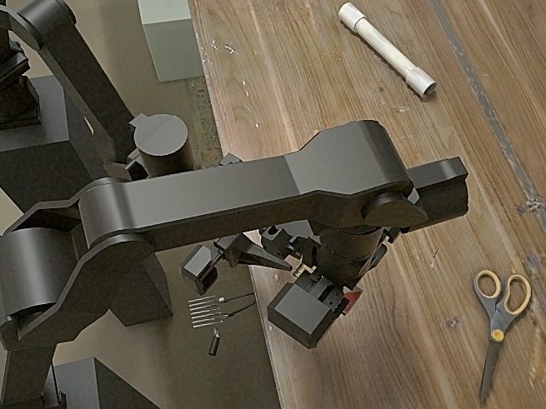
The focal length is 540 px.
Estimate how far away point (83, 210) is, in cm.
34.1
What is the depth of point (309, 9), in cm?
102.2
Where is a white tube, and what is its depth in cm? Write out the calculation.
Location: (412, 77)
Endpoints: (341, 7), (431, 92)
Apparent span = sqrt((431 - 341)**2 + (92 - 7)**2) = 124 px
True span ~ 23.3 cm
Depth = focal length * true span / apparent span = 540 * 23.3 / 124 = 101.5 cm
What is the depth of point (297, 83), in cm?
94.2
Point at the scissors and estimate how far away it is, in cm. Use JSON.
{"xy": [500, 312], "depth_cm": 77.8}
